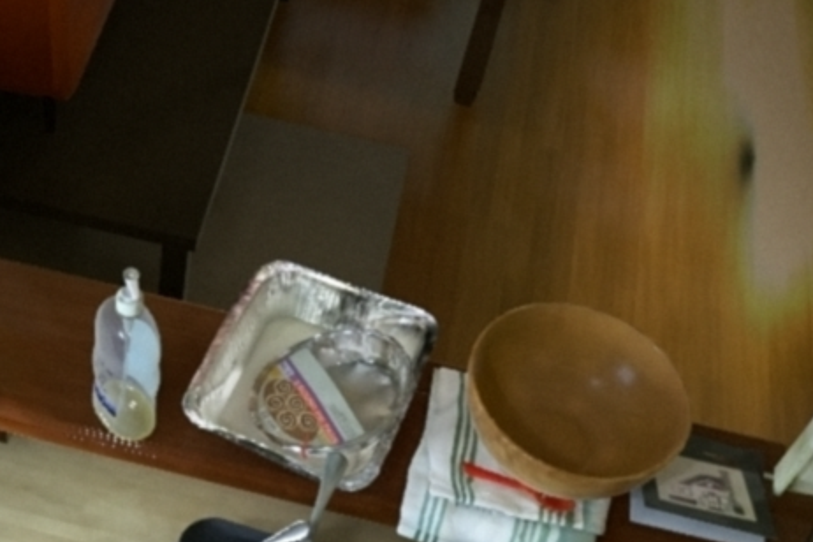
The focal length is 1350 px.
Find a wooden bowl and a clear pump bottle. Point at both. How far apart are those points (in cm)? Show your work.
Wooden bowl: pixel (593, 377), depth ≈ 178.2 cm
Clear pump bottle: pixel (124, 340), depth ≈ 157.0 cm
Offset across the image ≈ 60.8 cm
Depth offset = 178.2 − 157.0 = 21.2 cm
Straight-line distance = √(offset across the image² + depth offset²) = √(60.8² + 21.2²) = 64.4 cm
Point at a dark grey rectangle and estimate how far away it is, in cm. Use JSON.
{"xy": [715, 502], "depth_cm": 172.2}
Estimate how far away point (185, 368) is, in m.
1.795
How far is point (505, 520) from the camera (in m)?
1.695
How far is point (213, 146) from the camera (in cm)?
308.6
